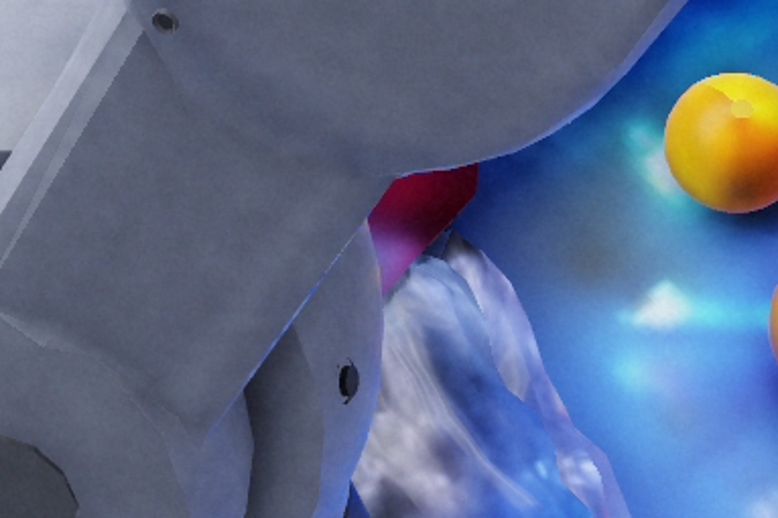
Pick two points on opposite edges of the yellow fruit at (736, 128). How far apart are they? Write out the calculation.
Physical size ~ 3.9 cm
Endpoints: (736, 73), (736, 213)
Apparent size = 213 - 73 = 140 px
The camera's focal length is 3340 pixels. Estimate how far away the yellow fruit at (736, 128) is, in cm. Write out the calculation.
Distance from the camera = focal length * physical size / apparent size = 3340 * 3.9 / 140 = 93.0 cm
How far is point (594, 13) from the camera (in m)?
0.386
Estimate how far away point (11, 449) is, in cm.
41.6
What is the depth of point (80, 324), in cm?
41.2
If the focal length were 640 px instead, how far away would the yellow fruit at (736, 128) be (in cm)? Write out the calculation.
Distance from the camera = focal length * physical size / apparent size = 640 * 3.9 / 140 = 17.8 cm
